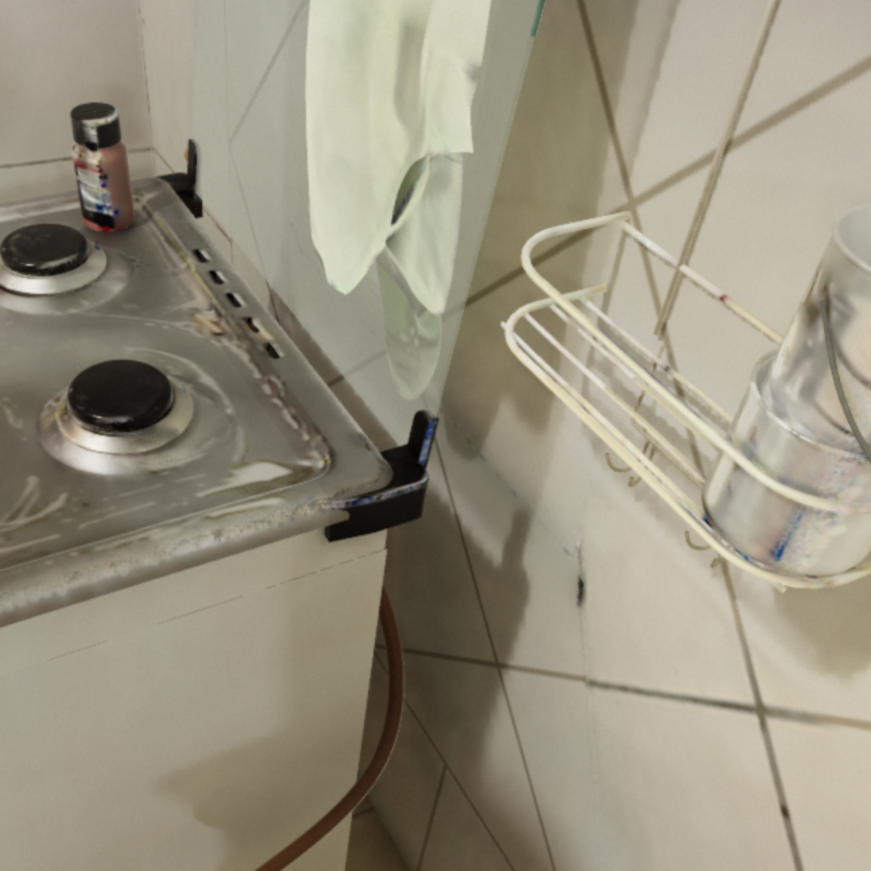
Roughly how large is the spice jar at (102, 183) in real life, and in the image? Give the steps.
Physical size ≈ 7.7 cm
Edge pixels: (99, 148), (108, 231)
Size in the image = √((108 − 99)² + (231 − 148)²) = 83 px
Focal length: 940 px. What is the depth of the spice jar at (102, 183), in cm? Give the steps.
Depth = focal length × physical size ÷ size in the image = 940 × 7.7 ÷ 83 = 87.2 cm
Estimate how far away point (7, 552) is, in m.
0.624
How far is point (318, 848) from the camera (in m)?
1.083
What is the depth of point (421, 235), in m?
0.612
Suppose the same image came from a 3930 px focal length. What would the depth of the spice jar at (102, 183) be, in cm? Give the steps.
Depth = focal length × physical size ÷ size in the image = 3930 × 7.7 ÷ 83 = 364.6 cm
